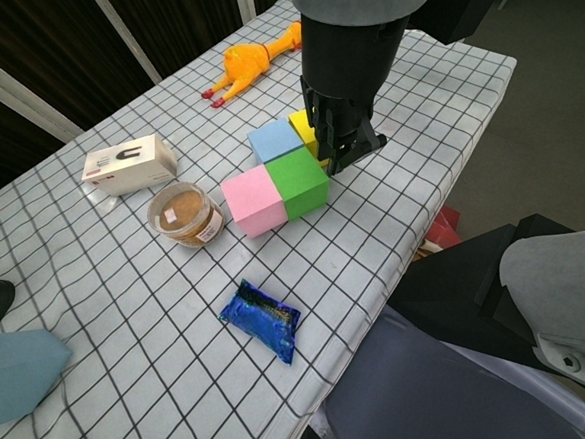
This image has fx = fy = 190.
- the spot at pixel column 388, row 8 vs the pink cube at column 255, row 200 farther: pink cube at column 255, row 200
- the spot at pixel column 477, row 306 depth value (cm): 25
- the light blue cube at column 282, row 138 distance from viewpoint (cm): 30
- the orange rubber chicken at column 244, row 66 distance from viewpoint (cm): 43
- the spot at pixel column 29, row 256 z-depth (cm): 33
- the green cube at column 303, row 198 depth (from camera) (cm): 27
